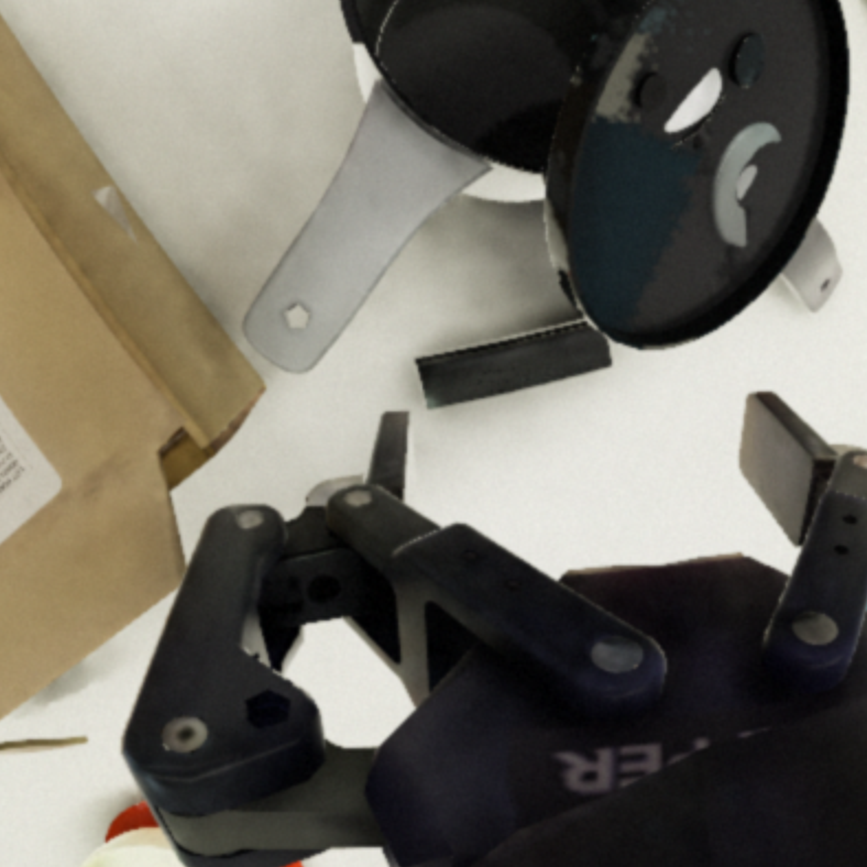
- Aim at the black pot lid at [758, 38] image vertical direction: Up
- forward gap from fingertips along the approach axis to the small black bar at [458, 379]: 62 mm
- jaws-to-point at [641, 295] translation: Right 23 mm / up 24 mm / forward 32 mm
- sideways offset of the small black bar at [458, 379] from fingertips: Left 28 mm
- required lateral move for the black pot lid at [758, 38]: Right
